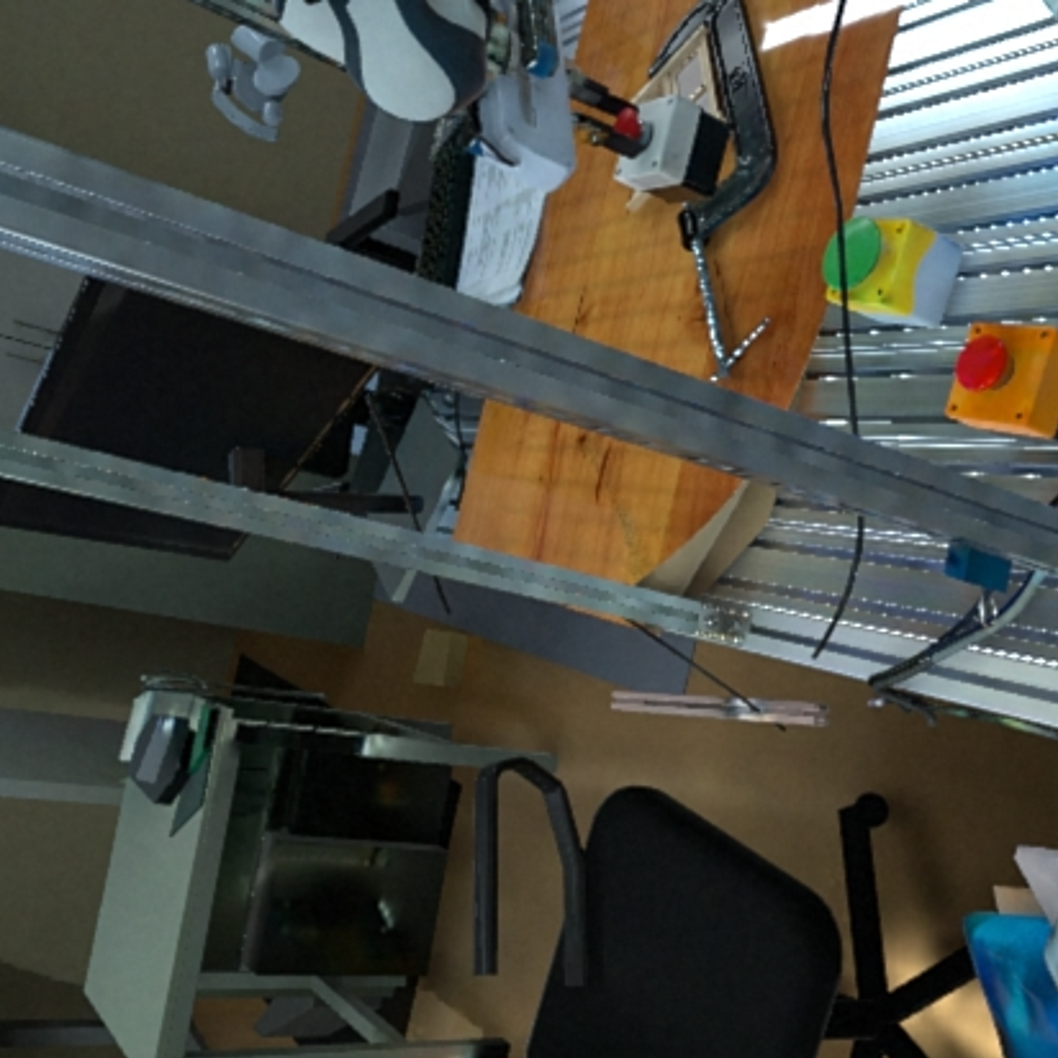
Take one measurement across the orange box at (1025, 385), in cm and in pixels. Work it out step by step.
Actual size ≈ 8.6 cm
Endpoints: (1009, 438), (1044, 326)
Apparent size = √((1044 − 1009)² + (438 − 326)²) = 117 px
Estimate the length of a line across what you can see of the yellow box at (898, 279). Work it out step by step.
Actual size ≈ 8.7 cm
Endpoints: (894, 323), (906, 218)
Apparent size = √((906 − 894)² + (323 − 218)²) = 106 px
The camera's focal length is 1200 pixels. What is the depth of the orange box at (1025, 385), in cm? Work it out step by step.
Depth = focal length × actual size ÷ apparent size = 1200 × 8.6 ÷ 117 = 88.2 cm
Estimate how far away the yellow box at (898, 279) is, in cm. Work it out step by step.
Depth = focal length × actual size ÷ apparent size = 1200 × 8.7 ÷ 106 = 98.5 cm
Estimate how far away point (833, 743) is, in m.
1.969
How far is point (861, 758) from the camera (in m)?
1.914
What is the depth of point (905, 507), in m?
0.558
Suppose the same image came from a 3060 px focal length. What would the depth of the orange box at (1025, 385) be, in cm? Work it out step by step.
Depth = focal length × actual size ÷ apparent size = 3060 × 8.6 ÷ 117 = 224.9 cm
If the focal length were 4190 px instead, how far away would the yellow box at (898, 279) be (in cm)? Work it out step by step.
Depth = focal length × actual size ÷ apparent size = 4190 × 8.7 ÷ 106 = 343.9 cm
